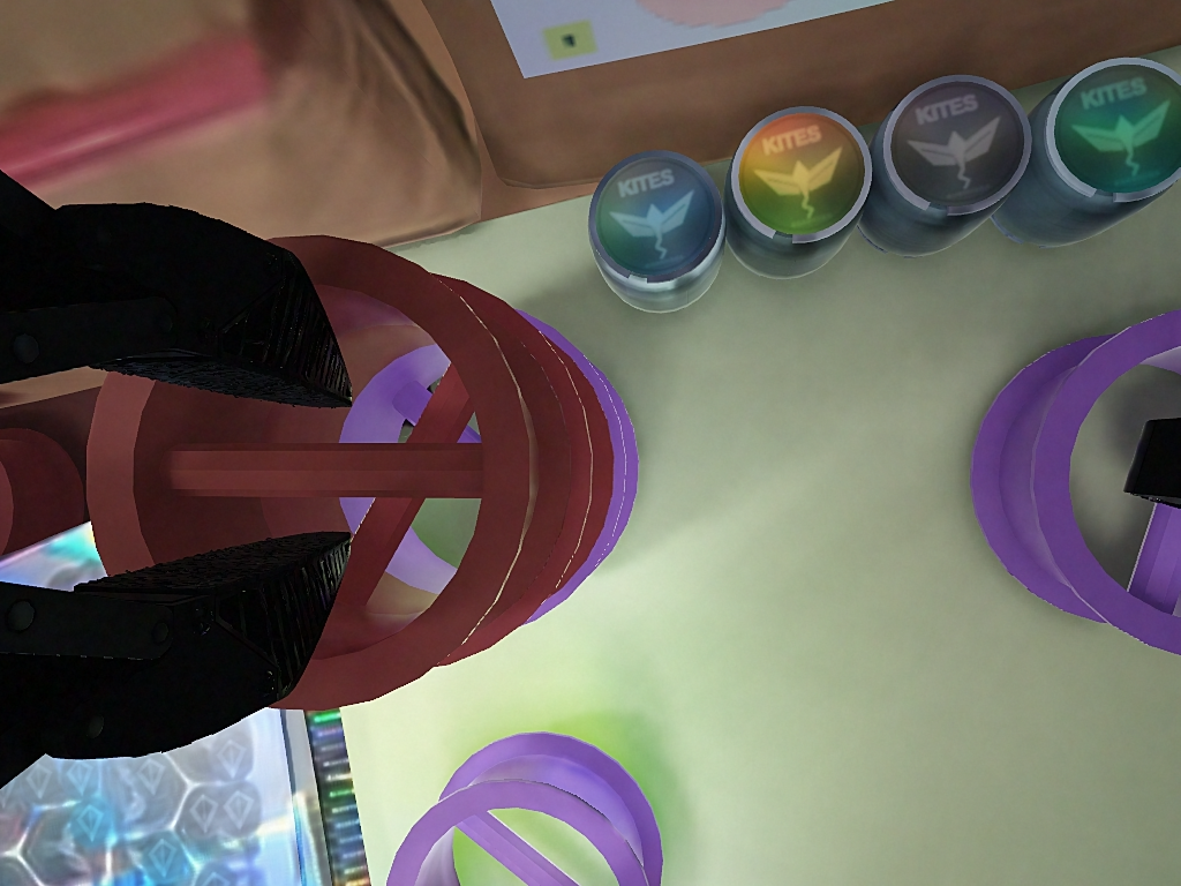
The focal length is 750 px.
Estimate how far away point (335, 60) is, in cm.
23.6
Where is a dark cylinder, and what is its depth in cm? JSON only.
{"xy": [777, 230], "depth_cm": 29.8}
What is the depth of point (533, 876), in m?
0.343
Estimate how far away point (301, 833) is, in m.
0.407
